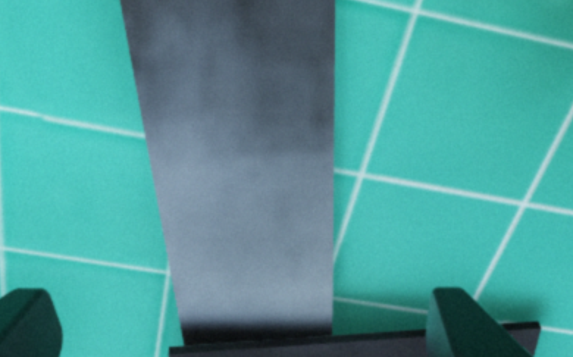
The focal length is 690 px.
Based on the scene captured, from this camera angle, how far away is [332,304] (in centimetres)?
11.6

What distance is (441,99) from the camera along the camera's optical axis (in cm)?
9.2

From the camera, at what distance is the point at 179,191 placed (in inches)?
3.94

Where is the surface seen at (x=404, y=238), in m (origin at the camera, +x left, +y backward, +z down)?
(-0.018, -0.107, 0.009)

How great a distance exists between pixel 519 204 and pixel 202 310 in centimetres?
5.3

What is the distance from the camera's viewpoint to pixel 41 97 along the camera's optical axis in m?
0.09

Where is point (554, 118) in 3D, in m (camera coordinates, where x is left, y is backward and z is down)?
(-0.037, -0.094, -0.008)

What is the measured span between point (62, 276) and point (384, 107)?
0.06 m

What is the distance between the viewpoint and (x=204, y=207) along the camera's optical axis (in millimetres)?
102

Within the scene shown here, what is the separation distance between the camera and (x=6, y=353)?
8.1 cm

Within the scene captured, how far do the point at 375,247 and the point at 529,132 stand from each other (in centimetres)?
2.9

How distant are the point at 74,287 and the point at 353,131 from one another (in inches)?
2.09

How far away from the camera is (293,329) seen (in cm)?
11.7

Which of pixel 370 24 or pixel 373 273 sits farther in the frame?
pixel 373 273

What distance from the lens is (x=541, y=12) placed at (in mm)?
85

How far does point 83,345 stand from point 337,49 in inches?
2.79

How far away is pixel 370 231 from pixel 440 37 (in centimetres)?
3.3

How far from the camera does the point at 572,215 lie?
104 millimetres

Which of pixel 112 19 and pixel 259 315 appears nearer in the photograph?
pixel 112 19

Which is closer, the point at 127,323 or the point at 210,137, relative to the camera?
the point at 210,137

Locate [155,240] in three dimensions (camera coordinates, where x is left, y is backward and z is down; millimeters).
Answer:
(20, -108, 10)
